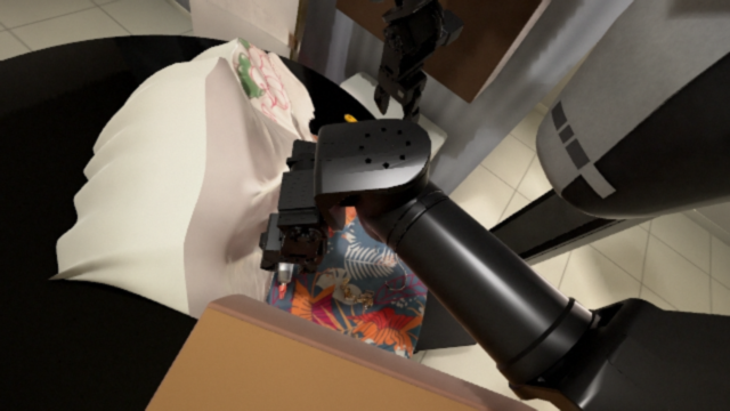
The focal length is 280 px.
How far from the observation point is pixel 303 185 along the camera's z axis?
28.8 cm

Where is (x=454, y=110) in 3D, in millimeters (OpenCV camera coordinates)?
(360, -383, 1143)

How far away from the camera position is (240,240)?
46.2cm

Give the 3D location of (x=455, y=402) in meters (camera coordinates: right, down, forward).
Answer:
(0.085, 0.184, 0.266)

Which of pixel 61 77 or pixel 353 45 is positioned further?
pixel 353 45

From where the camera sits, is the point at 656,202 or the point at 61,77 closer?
the point at 656,202

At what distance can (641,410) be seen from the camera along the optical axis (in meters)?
0.14

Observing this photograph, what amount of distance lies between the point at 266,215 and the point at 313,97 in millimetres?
469

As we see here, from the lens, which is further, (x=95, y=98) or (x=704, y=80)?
(x=95, y=98)

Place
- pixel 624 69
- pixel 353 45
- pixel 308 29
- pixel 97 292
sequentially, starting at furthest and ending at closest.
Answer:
pixel 308 29 → pixel 353 45 → pixel 97 292 → pixel 624 69

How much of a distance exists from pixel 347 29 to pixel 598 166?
1138 mm

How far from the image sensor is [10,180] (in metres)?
0.55

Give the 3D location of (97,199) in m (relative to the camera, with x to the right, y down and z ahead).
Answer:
(-0.448, -0.011, 0.477)

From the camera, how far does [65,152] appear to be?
0.59 metres

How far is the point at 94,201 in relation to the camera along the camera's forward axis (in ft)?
1.59

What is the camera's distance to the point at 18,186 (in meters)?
0.54

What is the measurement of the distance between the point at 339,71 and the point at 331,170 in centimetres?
133.3

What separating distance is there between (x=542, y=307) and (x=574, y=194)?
372mm

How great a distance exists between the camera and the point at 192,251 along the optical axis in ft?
1.23

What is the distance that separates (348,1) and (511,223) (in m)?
0.88

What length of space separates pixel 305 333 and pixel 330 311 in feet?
0.98

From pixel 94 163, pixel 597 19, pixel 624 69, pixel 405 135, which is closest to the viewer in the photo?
pixel 405 135

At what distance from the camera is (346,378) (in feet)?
0.84
